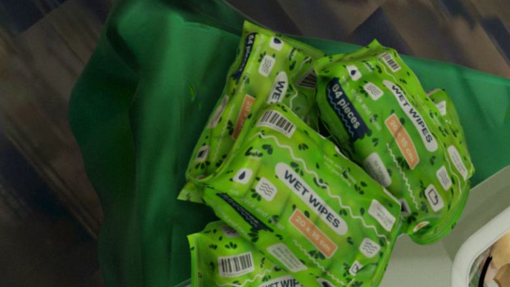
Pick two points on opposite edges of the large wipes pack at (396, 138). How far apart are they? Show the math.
Actual size ≈ 20.6 cm
Opposite edges: (336, 54), (457, 222)
Apparent size = √((457 − 336)² + (222 − 54)²) = 207 px
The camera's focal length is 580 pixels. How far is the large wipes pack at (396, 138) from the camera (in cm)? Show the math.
Distance = focal length × actual size ÷ apparent size = 580 × 20.6 ÷ 207 = 57.7 cm
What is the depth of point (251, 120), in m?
0.505
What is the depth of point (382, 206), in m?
0.508
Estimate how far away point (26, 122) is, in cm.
125.5
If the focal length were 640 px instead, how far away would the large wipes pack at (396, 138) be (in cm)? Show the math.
Distance = focal length × actual size ÷ apparent size = 640 × 20.6 ÷ 207 = 63.7 cm
